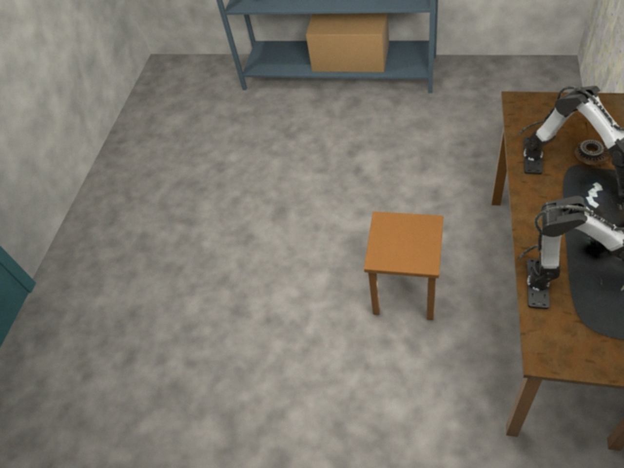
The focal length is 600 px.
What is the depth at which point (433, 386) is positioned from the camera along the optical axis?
2688mm

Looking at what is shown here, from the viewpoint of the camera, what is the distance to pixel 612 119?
6.572 feet

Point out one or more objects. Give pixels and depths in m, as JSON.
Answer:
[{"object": "slotted metal ring plate", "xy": [587, 155], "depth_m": 2.394}, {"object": "wooden stool", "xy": [409, 241], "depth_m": 2.645}]

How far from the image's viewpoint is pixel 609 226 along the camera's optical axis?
1.793 m

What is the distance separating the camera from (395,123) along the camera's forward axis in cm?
371.2

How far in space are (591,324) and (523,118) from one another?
100.5 centimetres

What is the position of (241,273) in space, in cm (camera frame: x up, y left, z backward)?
(-21.3, 38.0, -319.8)

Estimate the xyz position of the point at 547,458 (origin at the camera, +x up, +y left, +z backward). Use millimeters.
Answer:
(-922, -964, -2445)

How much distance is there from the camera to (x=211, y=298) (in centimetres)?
313.0

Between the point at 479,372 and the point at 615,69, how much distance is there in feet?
5.458

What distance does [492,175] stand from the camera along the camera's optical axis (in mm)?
3361

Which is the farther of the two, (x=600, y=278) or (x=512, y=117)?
(x=512, y=117)

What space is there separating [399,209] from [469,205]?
37.7 cm

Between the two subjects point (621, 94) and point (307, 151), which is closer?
point (621, 94)

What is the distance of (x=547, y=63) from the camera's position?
384.1cm

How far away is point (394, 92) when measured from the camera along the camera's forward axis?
3876mm

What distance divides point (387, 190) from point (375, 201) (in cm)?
10.2

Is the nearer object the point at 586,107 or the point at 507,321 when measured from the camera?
the point at 586,107
